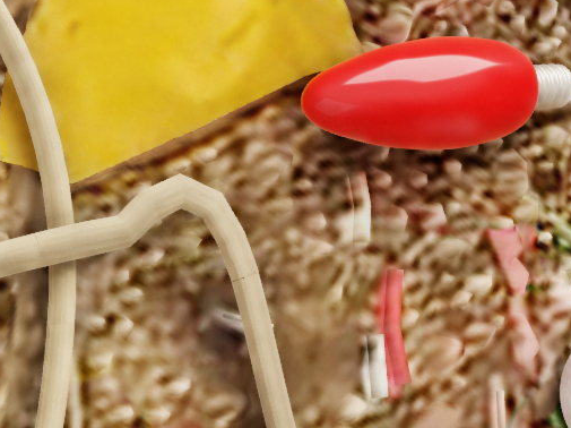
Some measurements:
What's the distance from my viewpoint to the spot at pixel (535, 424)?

280 mm

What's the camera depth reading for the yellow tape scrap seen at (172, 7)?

264 mm

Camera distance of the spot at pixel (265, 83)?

268 mm

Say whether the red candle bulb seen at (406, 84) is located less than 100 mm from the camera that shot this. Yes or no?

no

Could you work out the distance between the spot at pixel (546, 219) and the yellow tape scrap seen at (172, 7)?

100 mm

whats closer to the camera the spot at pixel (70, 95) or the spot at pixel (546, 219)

the spot at pixel (70, 95)

